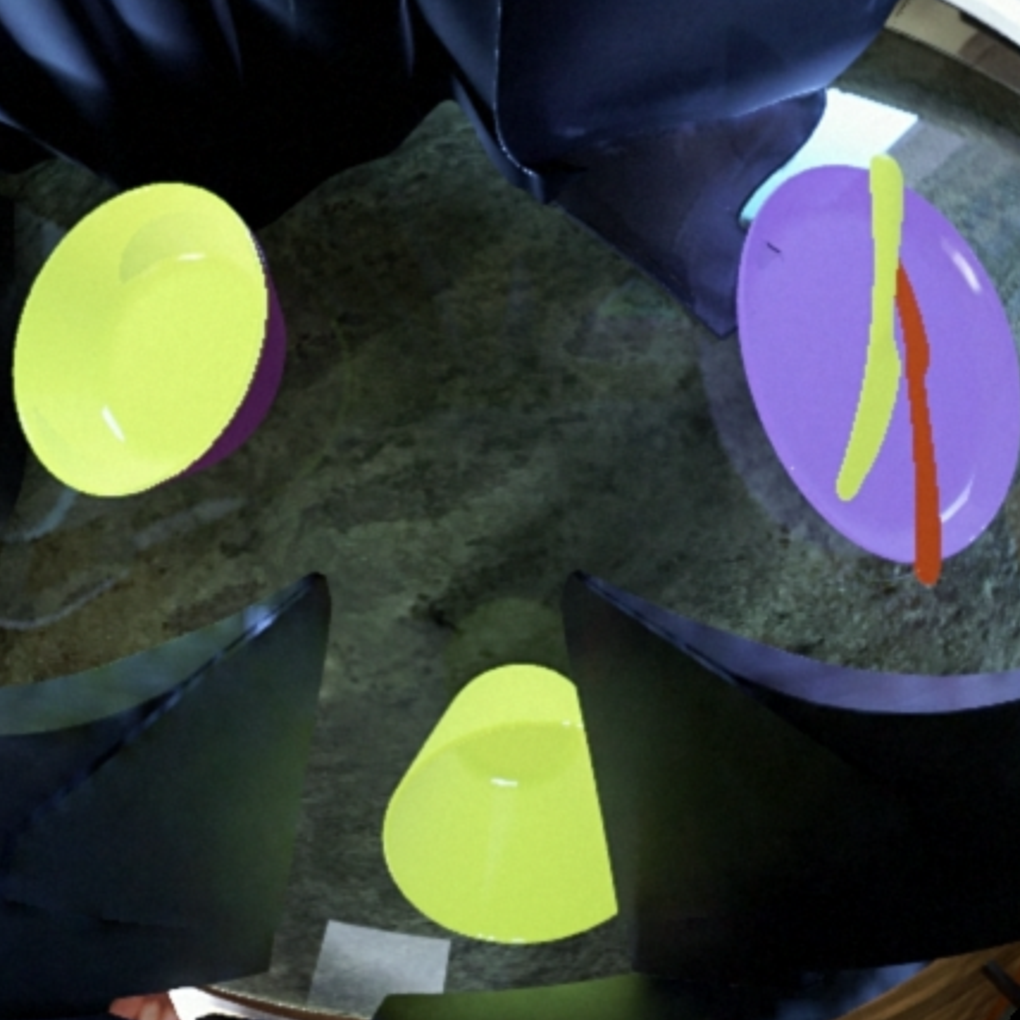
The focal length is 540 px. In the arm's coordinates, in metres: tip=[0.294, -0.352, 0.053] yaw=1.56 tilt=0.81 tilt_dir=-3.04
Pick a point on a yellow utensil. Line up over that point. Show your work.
Yellow utensil: pixel (885, 399)
Where the gripper would land: (468, 550)
Offset right in the picture ≈ 0.187 m
Offset up in the picture ≈ 0.062 m
Picture right, in the arm's axes = (cos(yaw), sin(yaw)) = (cos(1.56), sin(1.56)) = (0.011, 1.000)
Picture up, in the arm's axes = (-sin(yaw), cos(yaw)) = (-1.000, 0.011)
Move = offset right × picture right + offset up × picture up = 0.187 × (0.011, 1.000) + 0.062 × (-1.000, 0.011) = (-0.060, 0.188) m
Goal = tip + move = (0.294, -0.352) + (-0.060, 0.188) = (0.234, -0.164) m
Distance to move = √((-0.060)² + 0.188²) = 0.197 m
Lined up to begin with (within 0.02 m)? 0.197 ≥ 0.02, so no
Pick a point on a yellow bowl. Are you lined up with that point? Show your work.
Yellow bowl: pixel (139, 368)
Where the gripper would land: (468, 550)
Offset right in the picture ≈ -0.146 m
Offset up in the picture ≈ 0.077 m
Picture right, in the arm's axes = (cos(yaw), sin(yaw)) = (cos(1.56), sin(1.56)) = (0.011, 1.000)
Picture up, in the arm's axes = (-sin(yaw), cos(yaw)) = (-1.000, 0.011)
Move = offset right × picture right + offset up × picture up = -0.146 × (0.011, 1.000) + 0.077 × (-1.000, 0.011) = (-0.079, -0.145) m
Goal = tip + move = (0.294, -0.352) + (-0.079, -0.145) = (0.215, -0.497) m
Distance to move = √((-0.079)² + (-0.145)²) = 0.165 m
Lined up (within 0.02 m)? 0.165 ≥ 0.02, so no
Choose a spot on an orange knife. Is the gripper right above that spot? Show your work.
Orange knife: pixel (916, 327)
Where the gripper would land: (468, 550)
Offset right in the picture ≈ 0.215 m
Offset up in the picture ≈ 0.098 m
Picture right, in the arm's axes = (cos(yaw), sin(yaw)) = (cos(1.56), sin(1.56)) = (0.011, 1.000)
Picture up, in the arm's axes = (-sin(yaw), cos(yaw)) = (-1.000, 0.011)
Move = offset right × picture right + offset up × picture up = 0.215 × (0.011, 1.000) + 0.098 × (-1.000, 0.011) = (-0.096, 0.216) m
Goal = tip + move = (0.294, -0.352) + (-0.096, 0.216) = (0.198, -0.136) m
Distance to move = √((-0.096)² + 0.216²) = 0.236 m
Lined up (within 0.02 m)? 0.236 ≥ 0.02, so no
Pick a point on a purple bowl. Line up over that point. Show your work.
Purple bowl: pixel (241, 411)
Where the gripper would land: (468, 550)
Offset right in the picture ≈ -0.073 m
Offset up in the picture ≈ 0.047 m
Picture right, in the arm's axes = (cos(yaw), sin(yaw)) = (cos(1.56), sin(1.56)) = (0.011, 1.000)
Picture up, in the arm's axes = (-sin(yaw), cos(yaw)) = (-1.000, 0.011)
Move = offset right × picture right + offset up × picture up = -0.073 × (0.011, 1.000) + 0.047 × (-1.000, 0.011) = (-0.048, -0.072) m
Goal = tip + move = (0.294, -0.352) + (-0.048, -0.072) = (0.246, -0.424) m
Distance to move = √((-0.048)² + (-0.072)²) = 0.087 m
Lined up to begin with (within 0.02 m)? 0.087 ≥ 0.02, so no
